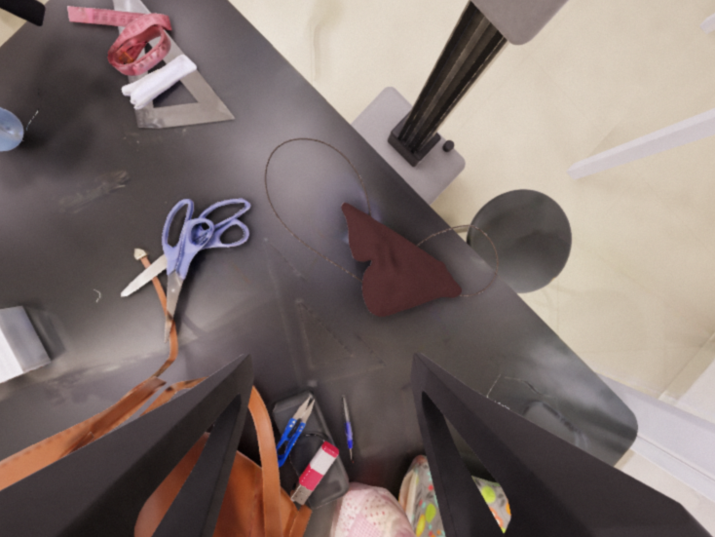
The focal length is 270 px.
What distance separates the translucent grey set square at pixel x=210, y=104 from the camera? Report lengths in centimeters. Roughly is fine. It's about 35 cm away.
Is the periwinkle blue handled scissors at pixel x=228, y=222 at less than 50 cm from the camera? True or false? true
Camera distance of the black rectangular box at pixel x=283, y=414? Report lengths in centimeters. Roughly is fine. Close to 35 cm.
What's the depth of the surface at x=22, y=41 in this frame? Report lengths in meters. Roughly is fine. Close to 0.33 m.
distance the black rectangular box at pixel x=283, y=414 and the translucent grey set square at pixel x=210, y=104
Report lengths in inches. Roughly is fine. About 16 in apart.
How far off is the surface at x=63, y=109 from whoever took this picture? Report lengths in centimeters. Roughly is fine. 34 cm, roughly.
